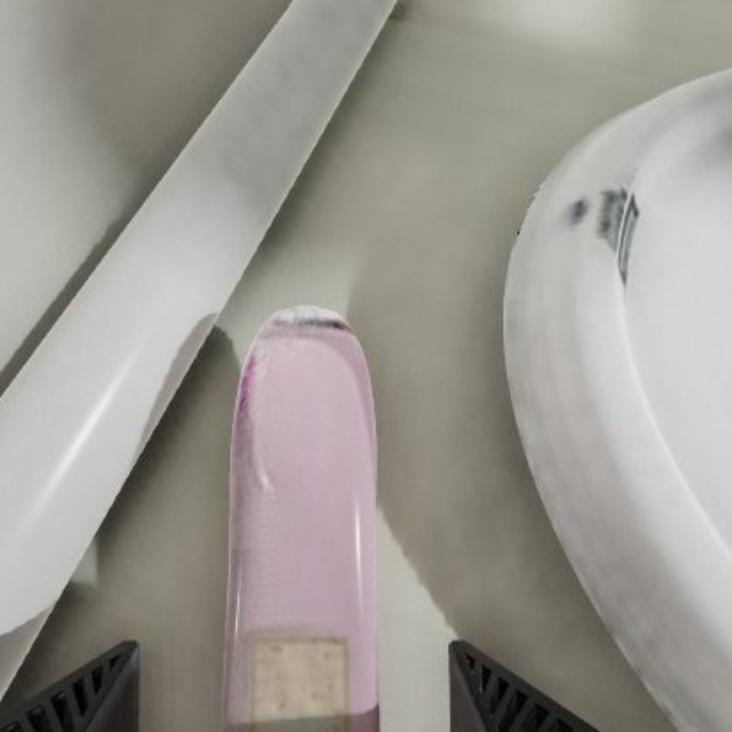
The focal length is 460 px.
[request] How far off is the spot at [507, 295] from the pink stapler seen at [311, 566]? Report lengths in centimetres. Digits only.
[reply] 7.6
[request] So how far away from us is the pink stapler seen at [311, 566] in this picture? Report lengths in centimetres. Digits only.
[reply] 7.9
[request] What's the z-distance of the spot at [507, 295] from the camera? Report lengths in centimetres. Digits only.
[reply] 11.6
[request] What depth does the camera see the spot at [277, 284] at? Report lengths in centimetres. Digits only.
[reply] 14.8
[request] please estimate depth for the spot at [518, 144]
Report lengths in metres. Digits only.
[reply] 0.178
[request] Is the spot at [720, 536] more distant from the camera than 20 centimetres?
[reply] no
